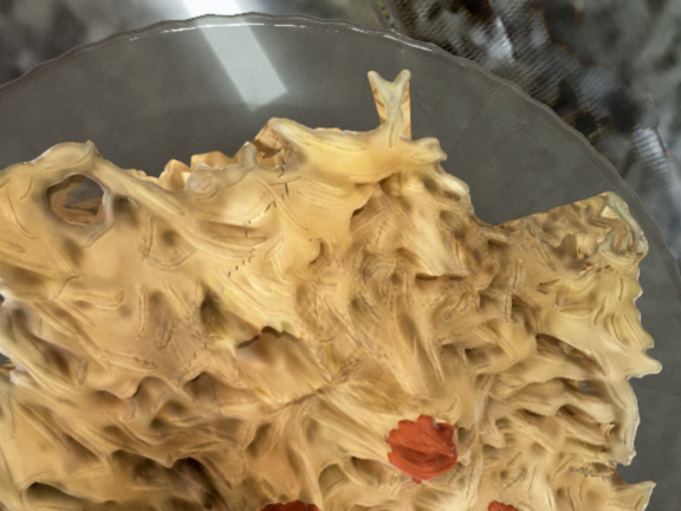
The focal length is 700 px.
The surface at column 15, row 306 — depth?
About 6.7in.

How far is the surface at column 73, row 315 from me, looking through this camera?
Around 6.4in.

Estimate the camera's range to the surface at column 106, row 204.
It's roughly 6.4in from the lens.

